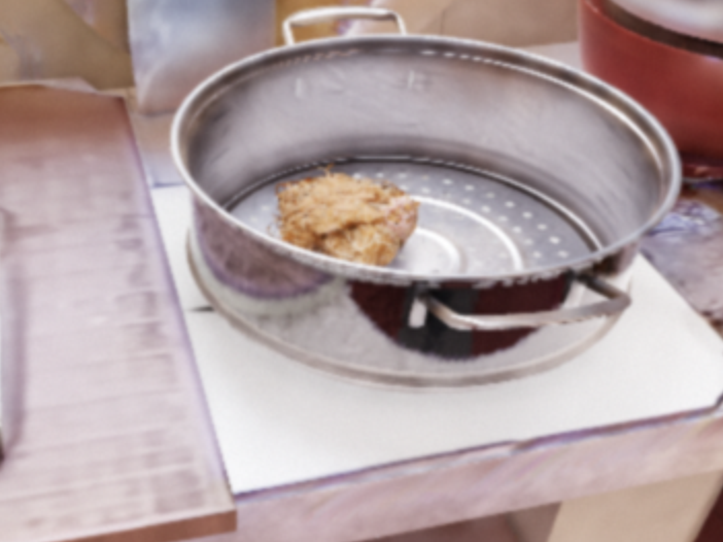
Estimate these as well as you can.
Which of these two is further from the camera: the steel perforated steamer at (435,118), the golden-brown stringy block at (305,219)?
Probably the steel perforated steamer.
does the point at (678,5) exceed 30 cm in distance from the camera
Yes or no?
yes
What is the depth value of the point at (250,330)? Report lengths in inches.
The point at (250,330) sits about 21.0 in away.
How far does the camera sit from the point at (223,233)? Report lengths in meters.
Roughly 0.519 m.
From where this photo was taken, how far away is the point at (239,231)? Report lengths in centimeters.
The camera is 50.5 cm from the point at (239,231).
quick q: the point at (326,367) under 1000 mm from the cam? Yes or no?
yes
